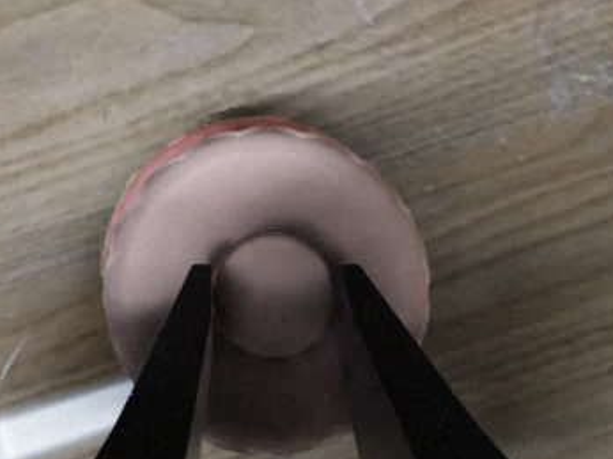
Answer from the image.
Input: As seen in the photo, which lies farther from the camera: point [514, 25] or point [346, 376]?
Output: Point [514, 25]
Input: What's the camera depth reading for point [89, 75]? [inches]
Output: Roughly 8.0 inches
Input: Looking at this photo, what's the depth of point [605, 215]? [inches]
Output: Roughly 9.0 inches
Input: Checking: how far is point [514, 25] from point [369, 59]? [inches]
Output: Roughly 2.0 inches
Input: Point [482, 257] — depth? [inches]
Output: Roughly 8.8 inches
Input: I'd like the distance from the camera to point [578, 321]. [inches]
Output: Roughly 9.0 inches
Input: distance camera point [369, 59]
[inches]
Output: Roughly 8.5 inches
Input: Compute the norm of the vector from point [89, 75] to point [346, 376]. [inches]
Output: Roughly 5.3 inches
